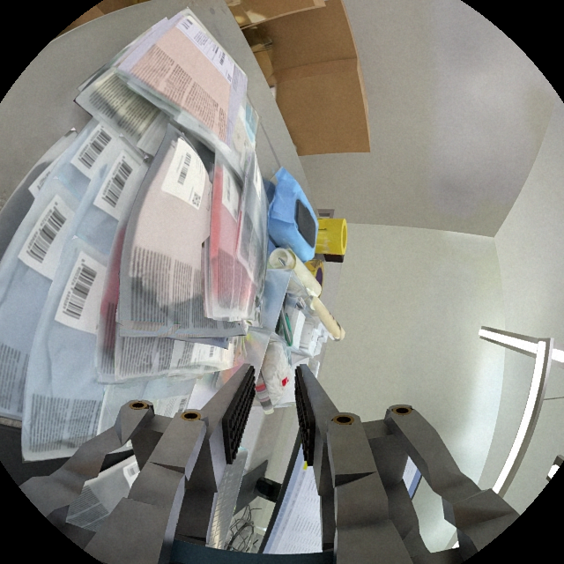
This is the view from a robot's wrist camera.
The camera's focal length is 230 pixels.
| tip-to-cream cylinder at (323, 317) offset (cm; count right and down and forward as positive) | 9, -2, 34 |
| end effector approach distance the clear package at (174, 253) (cm) | 2 |
| point (171, 356) relative offset (hand frame) (cm; use signs: + is right and down and forward) | -9, 0, 4 |
